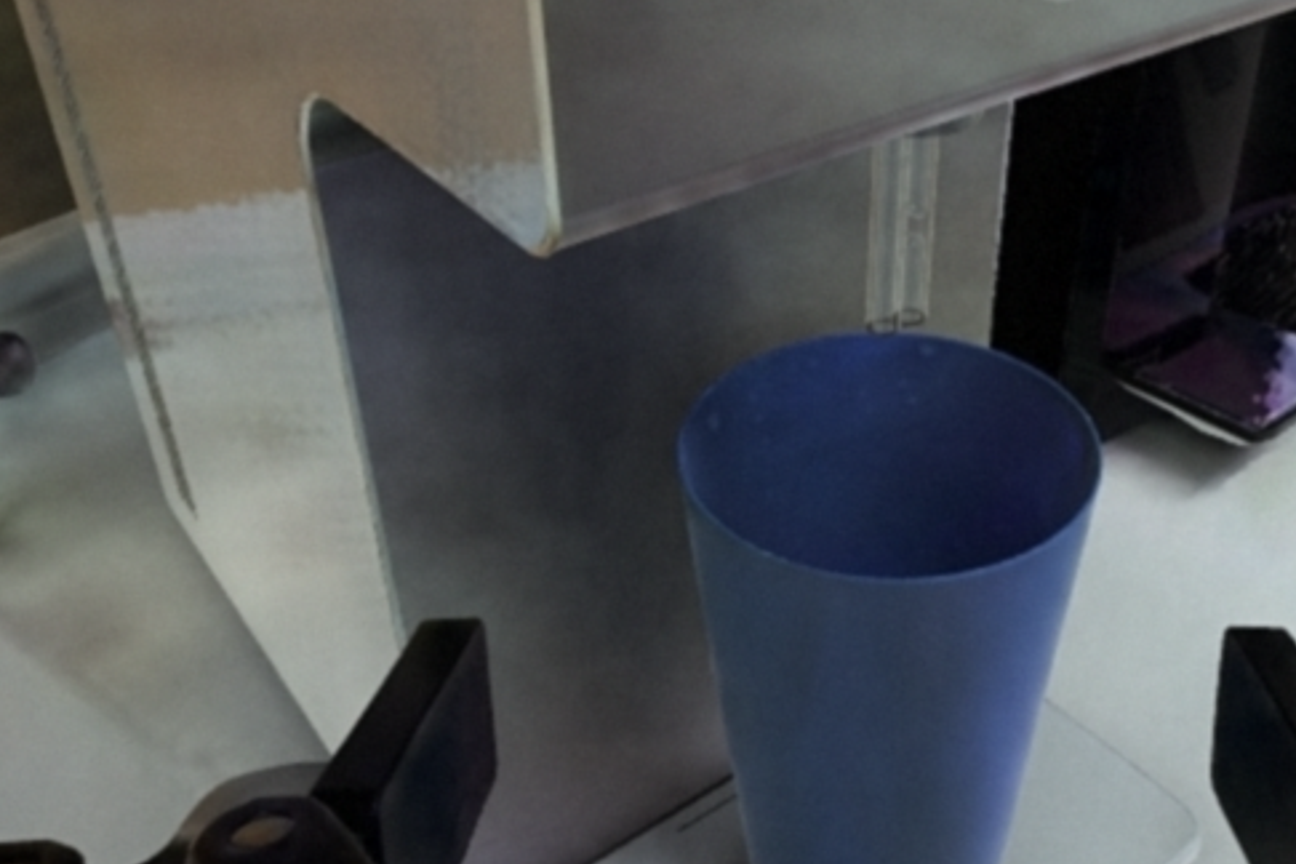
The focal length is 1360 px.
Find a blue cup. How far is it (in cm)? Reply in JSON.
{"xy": [929, 476], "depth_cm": 33.2}
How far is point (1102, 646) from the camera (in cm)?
47.1
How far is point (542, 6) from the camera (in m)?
0.150
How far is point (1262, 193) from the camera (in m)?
0.678
